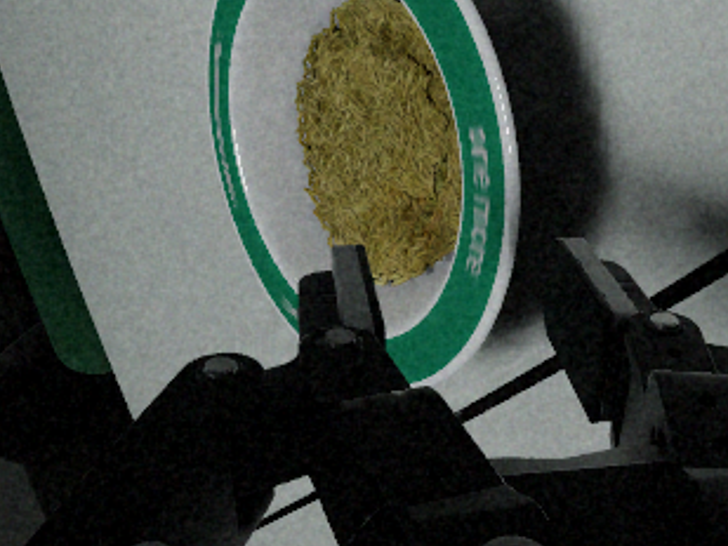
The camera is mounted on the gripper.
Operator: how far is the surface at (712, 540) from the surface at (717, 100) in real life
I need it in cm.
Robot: 15.5 cm
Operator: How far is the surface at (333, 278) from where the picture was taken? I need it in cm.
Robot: 15.7 cm
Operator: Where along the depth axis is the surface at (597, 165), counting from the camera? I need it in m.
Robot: 0.236 m
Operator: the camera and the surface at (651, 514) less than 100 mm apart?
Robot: yes
